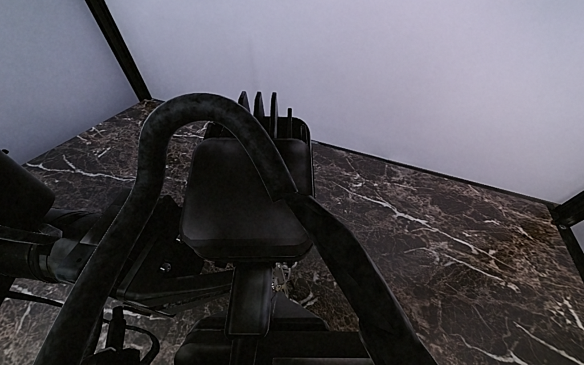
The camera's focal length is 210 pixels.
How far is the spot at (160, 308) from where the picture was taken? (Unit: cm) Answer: Approximately 15.2 centimetres.
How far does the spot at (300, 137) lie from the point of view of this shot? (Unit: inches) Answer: Approximately 2.9 inches.
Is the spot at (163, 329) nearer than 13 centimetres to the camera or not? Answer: No.
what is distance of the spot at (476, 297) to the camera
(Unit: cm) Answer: Approximately 32.0 centimetres.
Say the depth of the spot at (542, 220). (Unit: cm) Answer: Approximately 41.3 centimetres.
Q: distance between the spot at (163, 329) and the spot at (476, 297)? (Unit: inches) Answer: Approximately 17.7 inches.
